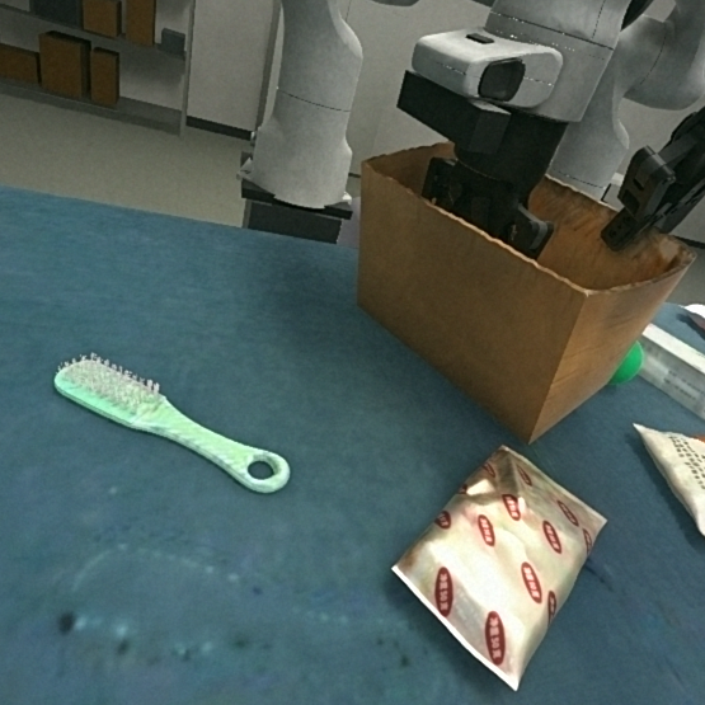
[request] Distance of the mint green hairbrush at pixel <144, 407> relative to the cardboard box at pixel <531, 314>?
[reply] 263 mm or so.
[request] How far into the scene is the mint green hairbrush at pixel <144, 407>, counting from the camera?
[reply] 308 mm or so.
[request] From the camera, how far is the cardboard box at pixel <531, 314>?
[reply] Depth: 312 mm.
[request] distance from camera to the surface at <637, 37>?
[reply] Maybe 674 mm.
[request] ok so the surface at <382, 206> and the surface at <429, 102>, which one is further away from the camera in this shot
[reply] The surface at <382, 206> is the more distant one.
[request] How far from the camera would you say the surface at <183, 443> is?
[reply] Depth: 298 mm.
